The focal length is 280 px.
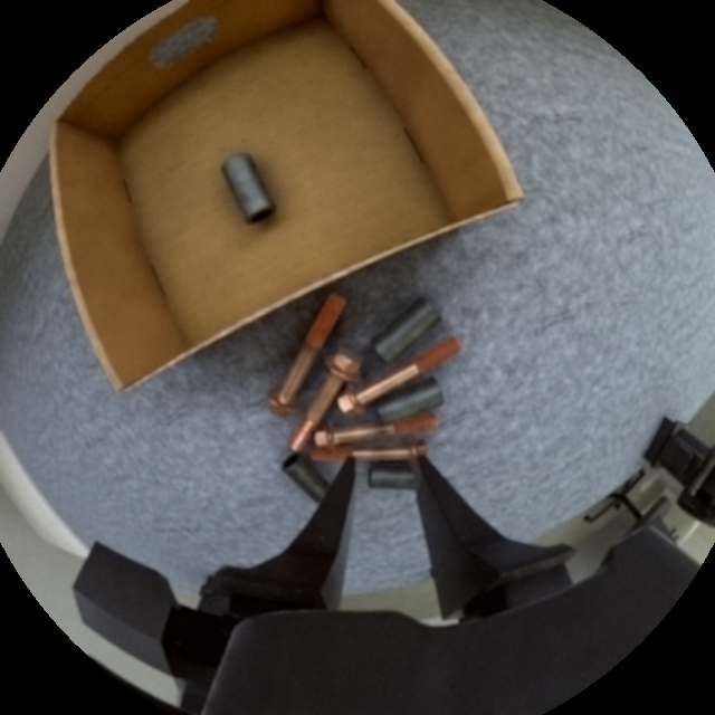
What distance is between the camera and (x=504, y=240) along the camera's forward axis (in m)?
0.133

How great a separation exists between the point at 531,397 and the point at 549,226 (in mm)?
114

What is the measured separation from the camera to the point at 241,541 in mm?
221

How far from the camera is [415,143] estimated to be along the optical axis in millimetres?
114

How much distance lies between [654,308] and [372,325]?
0.255 m

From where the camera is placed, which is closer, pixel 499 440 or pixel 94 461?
pixel 499 440

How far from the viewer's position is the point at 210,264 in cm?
13.5

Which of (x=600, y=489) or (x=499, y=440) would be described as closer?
(x=499, y=440)

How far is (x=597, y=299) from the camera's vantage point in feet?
0.464

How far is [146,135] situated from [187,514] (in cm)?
32.6

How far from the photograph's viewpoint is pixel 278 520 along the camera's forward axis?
20.5 cm

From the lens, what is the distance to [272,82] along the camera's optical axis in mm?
98

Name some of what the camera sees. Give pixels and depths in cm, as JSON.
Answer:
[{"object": "brown box", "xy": [178, 273], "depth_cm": 13.6}, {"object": "dark grey sleeve", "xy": [385, 404], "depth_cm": 14.9}, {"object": "copper bolt", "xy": [349, 359], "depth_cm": 13.8}]

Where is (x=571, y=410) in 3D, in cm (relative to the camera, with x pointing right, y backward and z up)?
(16.8, -17.0, -4.2)

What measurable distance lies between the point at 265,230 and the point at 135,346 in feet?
0.298

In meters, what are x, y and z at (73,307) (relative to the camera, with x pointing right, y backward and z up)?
(-0.241, -0.143, 0.042)

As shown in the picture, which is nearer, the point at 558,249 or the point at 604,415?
the point at 558,249

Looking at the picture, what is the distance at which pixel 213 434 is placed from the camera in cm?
17.6
